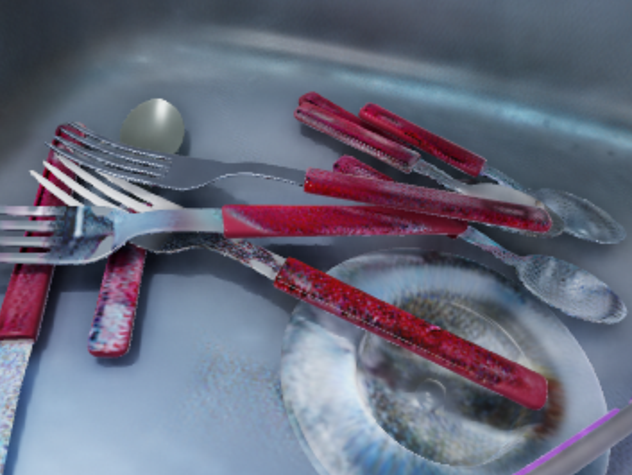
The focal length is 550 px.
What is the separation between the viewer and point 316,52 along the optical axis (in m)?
0.29

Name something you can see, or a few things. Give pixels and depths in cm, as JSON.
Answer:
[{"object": "teaspoon", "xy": [389, 155], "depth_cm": 24.1}, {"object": "red handled fork", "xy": [418, 336], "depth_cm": 18.0}]

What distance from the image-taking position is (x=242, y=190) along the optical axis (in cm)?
23.4

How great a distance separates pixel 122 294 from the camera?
18.0 centimetres

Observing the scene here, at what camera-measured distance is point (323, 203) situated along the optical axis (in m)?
0.24

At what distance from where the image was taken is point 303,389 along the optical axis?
0.17 m

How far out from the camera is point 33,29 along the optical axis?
234 millimetres

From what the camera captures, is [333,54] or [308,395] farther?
[333,54]

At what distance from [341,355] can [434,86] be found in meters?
0.17

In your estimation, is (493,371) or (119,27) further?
(119,27)

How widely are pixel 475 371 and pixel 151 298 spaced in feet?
0.37

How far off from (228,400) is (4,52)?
6.68 inches

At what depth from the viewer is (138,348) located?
178mm

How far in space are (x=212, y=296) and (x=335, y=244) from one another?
56 millimetres

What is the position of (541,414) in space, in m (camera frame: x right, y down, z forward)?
(0.076, 0.060, 0.183)

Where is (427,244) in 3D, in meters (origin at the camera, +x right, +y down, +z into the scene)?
(0.047, 0.003, 0.230)

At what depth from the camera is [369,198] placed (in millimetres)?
206

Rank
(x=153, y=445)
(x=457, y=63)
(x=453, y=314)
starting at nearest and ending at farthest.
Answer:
(x=153, y=445), (x=453, y=314), (x=457, y=63)
